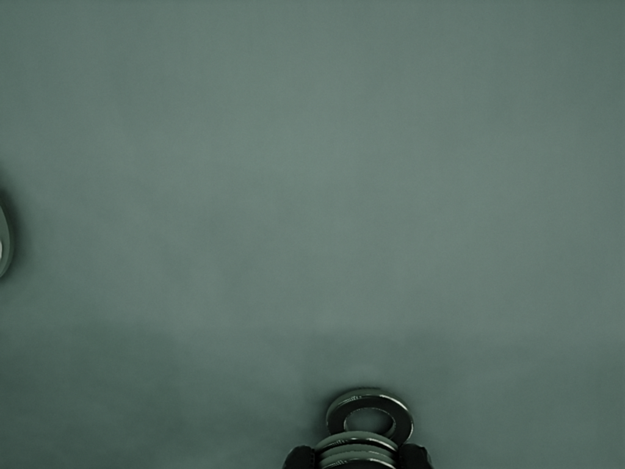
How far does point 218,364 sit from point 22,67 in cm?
6.7

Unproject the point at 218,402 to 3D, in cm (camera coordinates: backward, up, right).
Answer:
(-11.0, -3.9, -2.2)

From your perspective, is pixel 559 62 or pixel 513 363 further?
pixel 513 363

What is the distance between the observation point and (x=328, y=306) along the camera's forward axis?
0.312ft

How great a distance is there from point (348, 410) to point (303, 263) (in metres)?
0.037

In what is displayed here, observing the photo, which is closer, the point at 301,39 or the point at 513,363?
the point at 301,39

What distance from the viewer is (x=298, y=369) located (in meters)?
0.104

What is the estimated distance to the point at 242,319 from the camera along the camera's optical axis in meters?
0.098

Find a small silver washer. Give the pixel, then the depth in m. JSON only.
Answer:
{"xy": [395, 405], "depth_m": 0.103}

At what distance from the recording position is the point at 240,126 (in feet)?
0.260

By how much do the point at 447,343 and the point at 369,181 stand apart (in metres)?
0.039

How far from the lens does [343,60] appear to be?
73mm

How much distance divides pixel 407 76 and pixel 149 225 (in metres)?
0.053

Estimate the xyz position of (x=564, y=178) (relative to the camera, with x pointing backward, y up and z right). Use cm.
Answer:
(-8.0, 0.9, 4.2)

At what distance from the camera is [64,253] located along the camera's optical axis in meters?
0.093

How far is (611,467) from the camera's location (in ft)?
0.364

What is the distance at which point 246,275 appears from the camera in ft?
0.305
